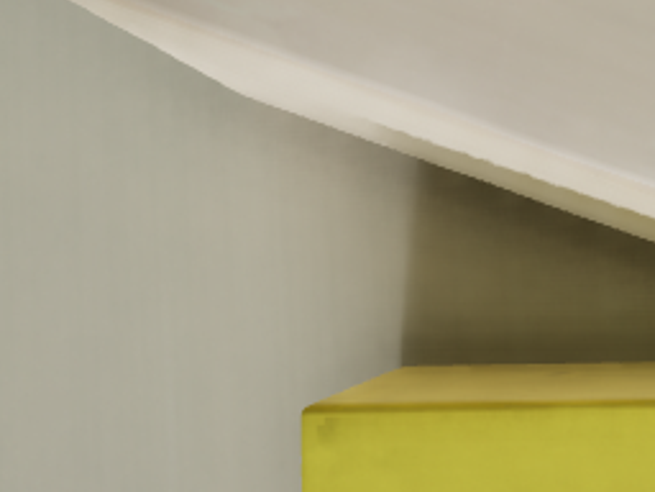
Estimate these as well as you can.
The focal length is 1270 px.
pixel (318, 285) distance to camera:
19 centimeters
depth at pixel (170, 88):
20 centimeters
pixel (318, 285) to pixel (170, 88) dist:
4 centimeters
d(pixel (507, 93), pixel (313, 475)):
4 centimeters
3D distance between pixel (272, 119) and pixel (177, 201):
2 centimeters
